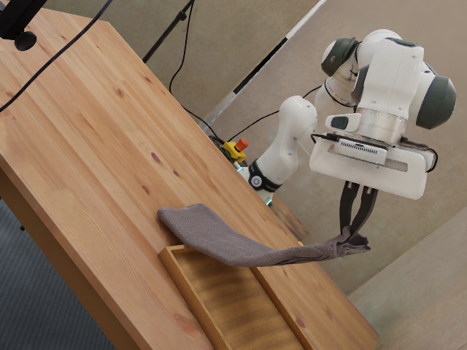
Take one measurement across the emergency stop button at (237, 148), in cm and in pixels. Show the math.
Real size: about 7.5 cm
Endpoints: (233, 142), (244, 159)
Size in the image = sqrt((244 - 233)^2 + (159 - 142)^2) = 20 px
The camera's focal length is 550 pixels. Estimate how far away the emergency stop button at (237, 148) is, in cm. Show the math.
Distance from the camera = focal length * real size / size in the image = 550 * 7.5 / 20 = 206.2 cm
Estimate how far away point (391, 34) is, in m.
1.222
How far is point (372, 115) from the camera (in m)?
0.913
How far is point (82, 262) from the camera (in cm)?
85.7
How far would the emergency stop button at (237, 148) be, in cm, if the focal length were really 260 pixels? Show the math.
Distance from the camera = focal length * real size / size in the image = 260 * 7.5 / 20 = 97.5 cm
